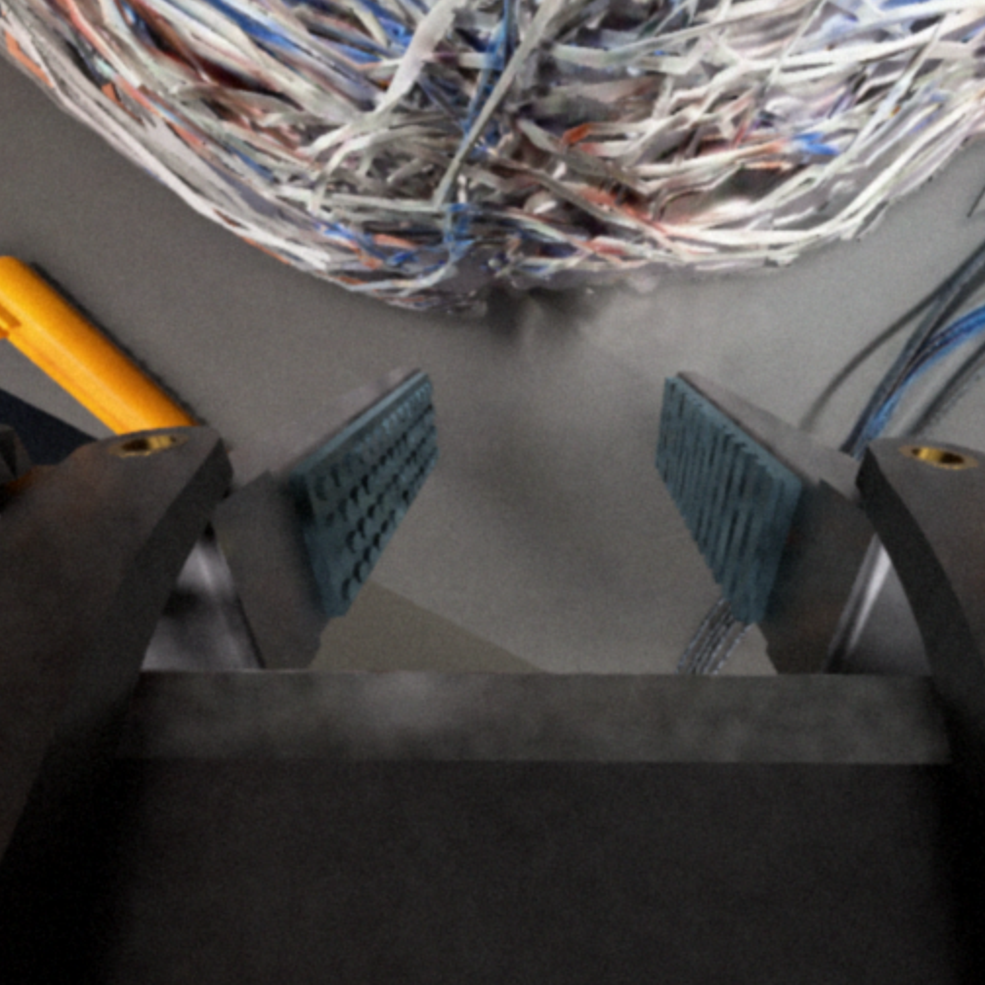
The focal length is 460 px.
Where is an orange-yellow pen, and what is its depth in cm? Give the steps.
Pixel: (14, 313)
Endpoints: (50, 376), (93, 325)
Span in the image = sqrt((93 - 50)^2 + (376 - 325)^2) = 67 px
Real span ≈ 2.3 cm
Depth = focal length * real span / span in the image = 460 * 2.3 / 67 = 15.8 cm
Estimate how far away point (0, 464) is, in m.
0.04
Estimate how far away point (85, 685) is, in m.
0.02
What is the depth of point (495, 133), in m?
0.10
